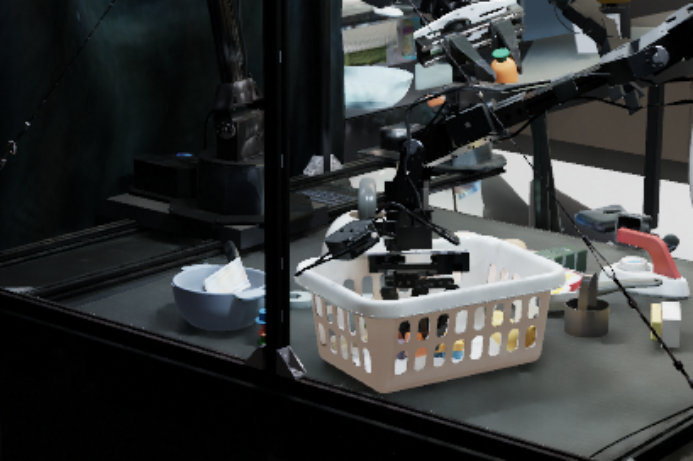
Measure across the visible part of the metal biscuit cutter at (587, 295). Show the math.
Real size ≈ 8.0 cm
Opposite edges: (587, 271), (587, 336)
Size in pixels = 336 - 271 = 65 px
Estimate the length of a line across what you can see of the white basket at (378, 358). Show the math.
Real size ≈ 29.8 cm
Opposite edges: (317, 335), (565, 282)
Size in pixels = √((565 - 317)² + (335 - 282)²) = 254 px
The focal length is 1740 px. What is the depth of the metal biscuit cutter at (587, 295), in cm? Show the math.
Depth = focal length · real size / size in pixels = 1740 · 8.0 / 65 = 214.2 cm
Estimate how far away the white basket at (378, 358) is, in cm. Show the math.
Depth = focal length · real size / size in pixels = 1740 · 29.8 / 254 = 204.1 cm
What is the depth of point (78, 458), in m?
2.599
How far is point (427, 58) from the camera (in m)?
2.246
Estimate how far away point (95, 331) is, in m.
2.077
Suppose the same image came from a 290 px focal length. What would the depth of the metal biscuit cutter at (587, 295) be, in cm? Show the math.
Depth = focal length · real size / size in pixels = 290 · 8.0 / 65 = 35.7 cm
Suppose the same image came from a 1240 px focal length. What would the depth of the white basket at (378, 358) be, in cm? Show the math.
Depth = focal length · real size / size in pixels = 1240 · 29.8 / 254 = 145.5 cm
